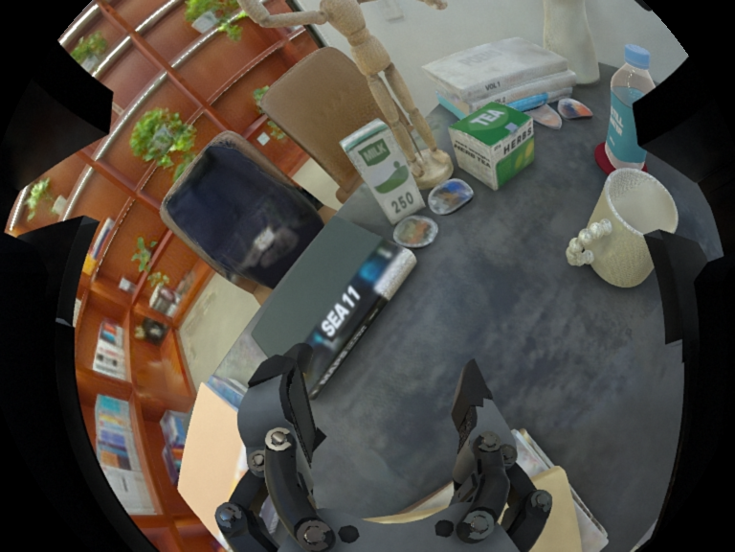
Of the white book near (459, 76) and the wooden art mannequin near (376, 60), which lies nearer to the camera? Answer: Looks like the wooden art mannequin.
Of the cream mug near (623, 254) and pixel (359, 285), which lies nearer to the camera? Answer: Looks like the cream mug near (623, 254).
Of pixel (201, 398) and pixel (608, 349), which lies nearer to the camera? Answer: Looks like pixel (608, 349).
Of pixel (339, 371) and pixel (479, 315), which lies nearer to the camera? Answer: Looks like pixel (479, 315).
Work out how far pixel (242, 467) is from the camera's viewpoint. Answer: Its depth is about 9.3 inches.
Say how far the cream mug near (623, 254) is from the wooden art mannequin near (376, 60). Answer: Approximately 12.0 inches.
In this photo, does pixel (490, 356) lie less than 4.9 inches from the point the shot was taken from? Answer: No
